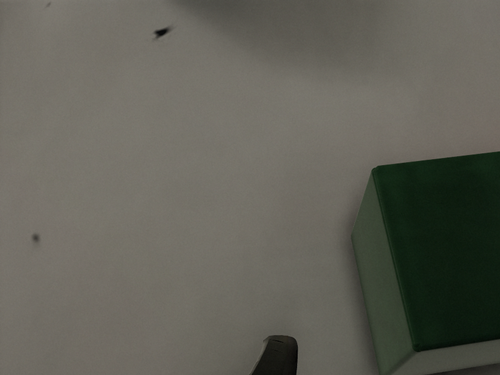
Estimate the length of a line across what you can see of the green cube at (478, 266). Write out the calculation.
True size ≈ 6.1 cm
Edges: (461, 155), (494, 363)
Size in pixels = sqrt((494 - 461)^2 + (363 - 155)^2) = 211 px
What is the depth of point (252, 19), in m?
0.239
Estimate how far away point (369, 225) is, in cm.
16.6
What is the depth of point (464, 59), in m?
0.235
